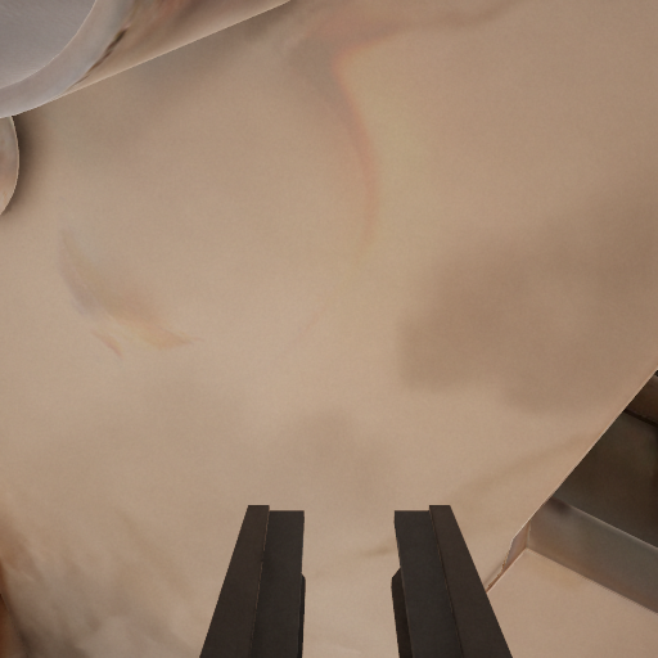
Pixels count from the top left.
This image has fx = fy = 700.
Prompt: Is it more than 54 mm from the camera to pixel x=460, y=587? Write 1 for yes and 0 for no.
Response: 1

Prompt: From the camera's point of view, is pixel x=427, y=616 more than 80 mm away? Write 1 for yes and 0 for no.
Response: 1

Prompt: pixel x=239, y=613 further than 200 mm from cam
Write 1 for yes and 0 for no.
Response: 0

